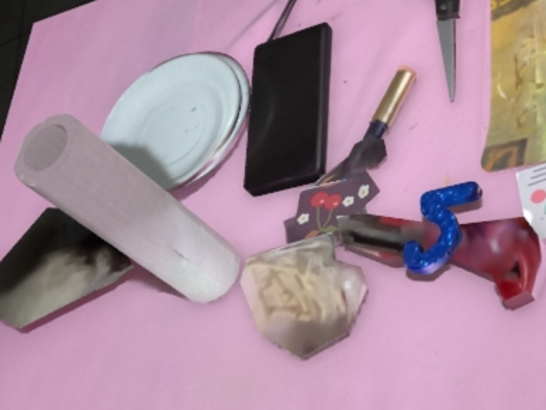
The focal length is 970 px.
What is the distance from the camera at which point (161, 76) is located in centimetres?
95.6

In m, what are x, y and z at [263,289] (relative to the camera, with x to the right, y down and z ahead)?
(-0.007, 0.067, 0.780)

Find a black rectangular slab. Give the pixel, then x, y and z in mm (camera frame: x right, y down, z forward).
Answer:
(284, 76), at (11, -117, 888)

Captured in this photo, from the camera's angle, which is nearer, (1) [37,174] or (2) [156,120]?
(1) [37,174]

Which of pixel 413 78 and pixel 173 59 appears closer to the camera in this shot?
pixel 413 78

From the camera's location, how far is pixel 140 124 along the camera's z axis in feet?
3.120

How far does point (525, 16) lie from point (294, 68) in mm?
214

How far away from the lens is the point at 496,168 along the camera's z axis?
0.735 m

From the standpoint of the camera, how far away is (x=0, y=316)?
3.014 feet

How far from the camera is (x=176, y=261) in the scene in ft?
2.520

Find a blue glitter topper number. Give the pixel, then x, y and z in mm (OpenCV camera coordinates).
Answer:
(431, 258), at (113, 38, 695)

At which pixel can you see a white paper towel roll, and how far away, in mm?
[85, 186], 683 mm

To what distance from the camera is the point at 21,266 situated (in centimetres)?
92.2

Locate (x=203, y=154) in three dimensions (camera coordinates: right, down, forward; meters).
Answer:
(-0.063, -0.046, 0.887)

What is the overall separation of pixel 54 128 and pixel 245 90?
0.245m

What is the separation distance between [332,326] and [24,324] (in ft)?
1.039

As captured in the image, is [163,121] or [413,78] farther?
[163,121]

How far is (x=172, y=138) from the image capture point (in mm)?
918

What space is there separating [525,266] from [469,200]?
0.069 meters

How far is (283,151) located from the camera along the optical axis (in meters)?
0.844
